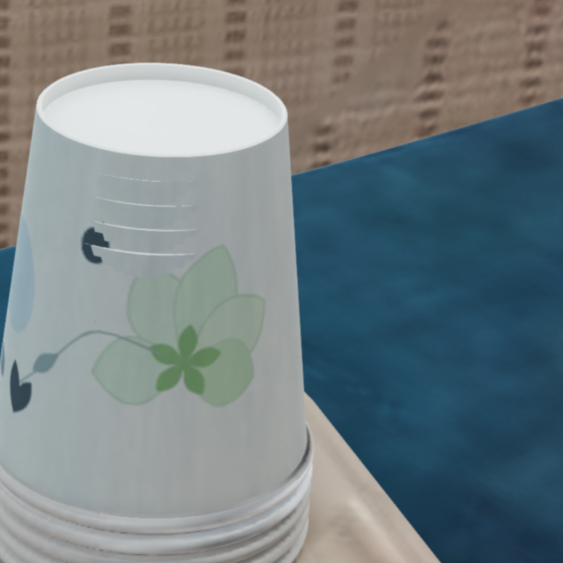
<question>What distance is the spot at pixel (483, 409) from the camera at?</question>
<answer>Estimated at 639 mm.</answer>
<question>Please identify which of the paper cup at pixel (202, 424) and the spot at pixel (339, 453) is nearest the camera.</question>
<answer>Should be the paper cup at pixel (202, 424).</answer>
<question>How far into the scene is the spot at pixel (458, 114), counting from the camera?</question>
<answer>I'd say 1216 mm.</answer>
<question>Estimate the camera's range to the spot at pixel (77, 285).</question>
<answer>Maybe 439 mm.</answer>
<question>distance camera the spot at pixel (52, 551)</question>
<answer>459 mm from the camera.</answer>
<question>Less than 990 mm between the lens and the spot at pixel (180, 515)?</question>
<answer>Yes.</answer>
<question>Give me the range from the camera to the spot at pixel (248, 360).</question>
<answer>448 mm from the camera.</answer>
